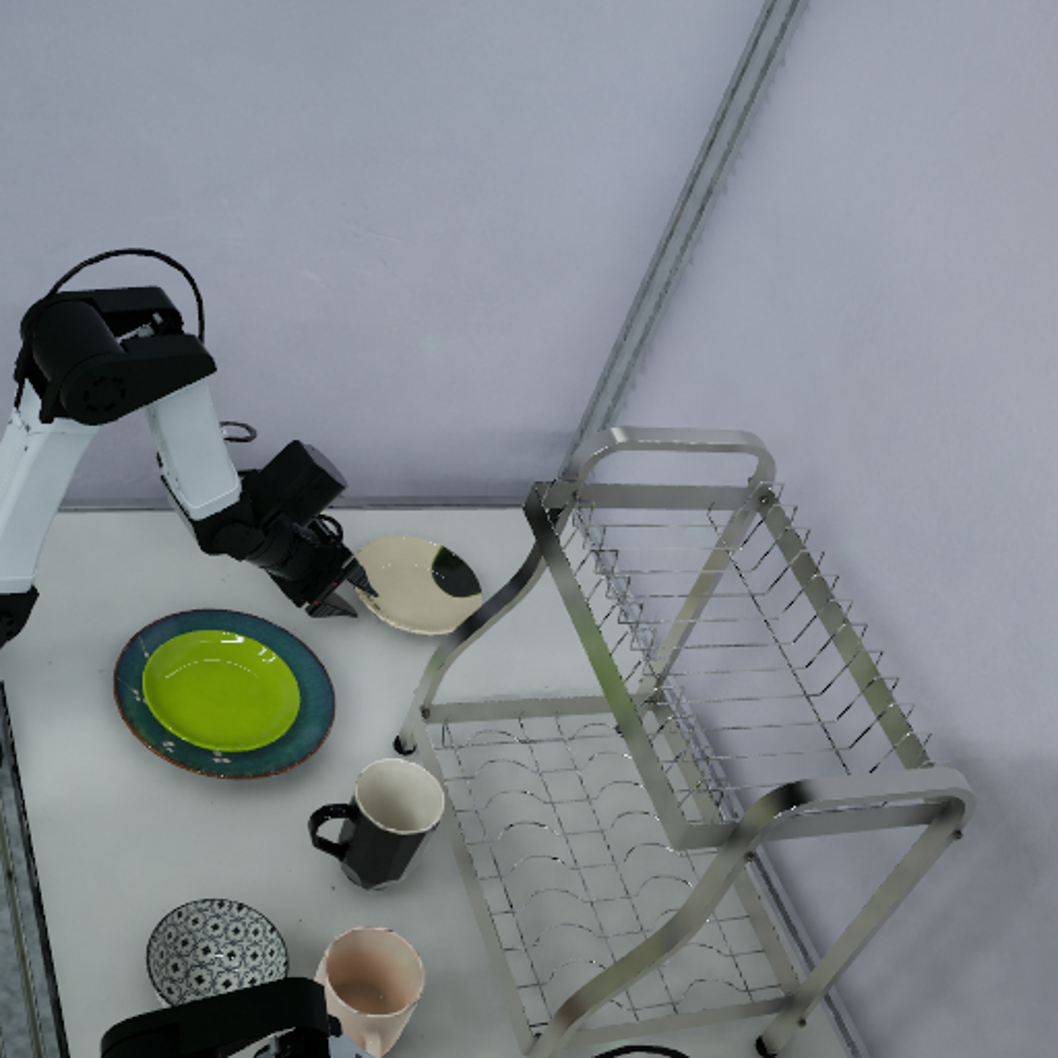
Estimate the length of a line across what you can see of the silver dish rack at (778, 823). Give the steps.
Actual size: about 49.4 cm
Opposite edges: (518, 570), (795, 1033)
Size in the image = sqrt((795 - 518)^2 + (1033 - 570)^2) = 540 px
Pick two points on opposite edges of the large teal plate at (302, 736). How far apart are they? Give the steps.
Actual size: about 21.4 cm
Opposite edges: (114, 694), (334, 694)
Size in the image = 334 - 114 = 220 px
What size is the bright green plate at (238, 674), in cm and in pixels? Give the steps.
Actual size: about 15.2 cm
Opposite edges: (143, 691), (299, 691)
Size in the image = 299 - 143 = 156 px
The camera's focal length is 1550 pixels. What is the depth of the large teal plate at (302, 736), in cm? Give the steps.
Depth = focal length * actual size / size in the image = 1550 * 21.4 / 220 = 150.8 cm
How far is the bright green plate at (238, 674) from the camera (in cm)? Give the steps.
Depth = focal length * actual size / size in the image = 1550 * 15.2 / 156 = 151.0 cm
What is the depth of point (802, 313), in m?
1.566
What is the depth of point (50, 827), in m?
1.374
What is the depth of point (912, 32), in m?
1.407
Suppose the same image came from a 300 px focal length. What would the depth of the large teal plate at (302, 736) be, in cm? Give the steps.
Depth = focal length * actual size / size in the image = 300 * 21.4 / 220 = 29.2 cm
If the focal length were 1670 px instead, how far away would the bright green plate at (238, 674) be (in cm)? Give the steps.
Depth = focal length * actual size / size in the image = 1670 * 15.2 / 156 = 162.7 cm
